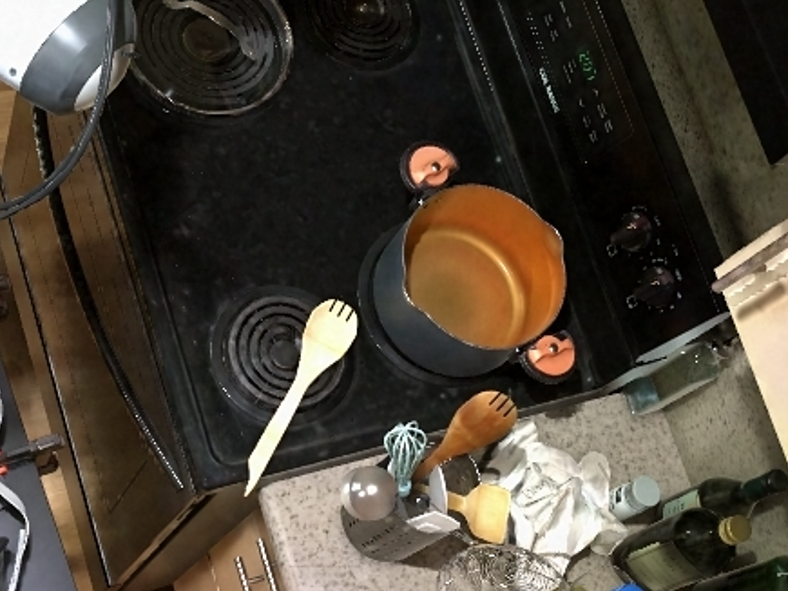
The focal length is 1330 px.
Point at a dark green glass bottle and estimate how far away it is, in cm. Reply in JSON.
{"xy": [749, 590], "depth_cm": 171.0}
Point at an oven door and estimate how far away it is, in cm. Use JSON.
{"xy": [125, 488], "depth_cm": 194.2}
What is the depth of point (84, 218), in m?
1.841
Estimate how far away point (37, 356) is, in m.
2.360
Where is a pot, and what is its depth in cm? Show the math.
Location: (462, 272)
Opposite edges: (462, 376), (504, 190)
Apparent span = sqrt((504 - 462)^2 + (376 - 190)^2) = 191 px
Actual span: about 24.9 cm
Depth = focal length * actual span / apparent span = 1330 * 24.9 / 191 = 173.4 cm
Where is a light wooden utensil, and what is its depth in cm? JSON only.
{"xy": [325, 341], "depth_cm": 169.8}
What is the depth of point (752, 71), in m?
1.033
